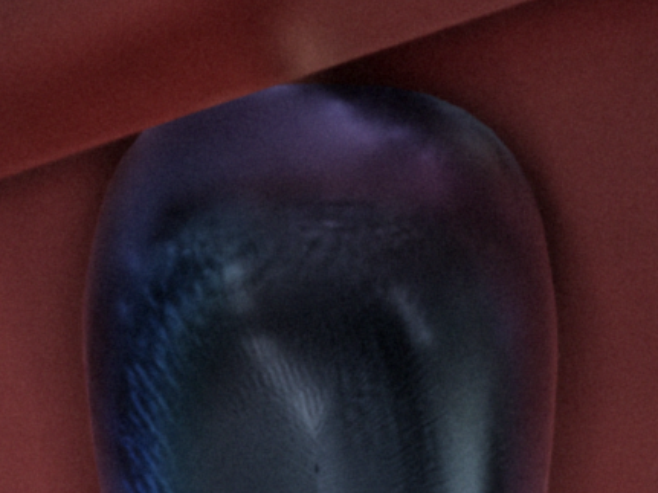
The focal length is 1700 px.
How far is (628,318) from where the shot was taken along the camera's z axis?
149 millimetres

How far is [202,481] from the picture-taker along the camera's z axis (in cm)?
13.4

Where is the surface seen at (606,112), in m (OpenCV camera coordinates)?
(0.022, -0.011, 0.137)

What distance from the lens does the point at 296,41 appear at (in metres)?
0.12

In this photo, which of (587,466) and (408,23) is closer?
(408,23)

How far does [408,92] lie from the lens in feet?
0.45

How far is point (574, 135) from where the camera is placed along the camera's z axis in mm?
138

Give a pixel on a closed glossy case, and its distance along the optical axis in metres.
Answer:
(402, 342), 0.126 metres

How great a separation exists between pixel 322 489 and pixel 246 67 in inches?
1.35

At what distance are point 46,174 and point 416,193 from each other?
33mm

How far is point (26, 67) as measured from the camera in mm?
123

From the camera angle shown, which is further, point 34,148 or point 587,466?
point 587,466

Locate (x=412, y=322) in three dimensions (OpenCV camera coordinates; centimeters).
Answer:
(0.6, 0.6, 12.6)

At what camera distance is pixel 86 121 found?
4.93 inches

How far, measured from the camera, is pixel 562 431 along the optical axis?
6.15 inches

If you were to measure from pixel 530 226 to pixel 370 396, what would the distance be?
0.76 inches

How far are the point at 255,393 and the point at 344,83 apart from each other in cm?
2.6
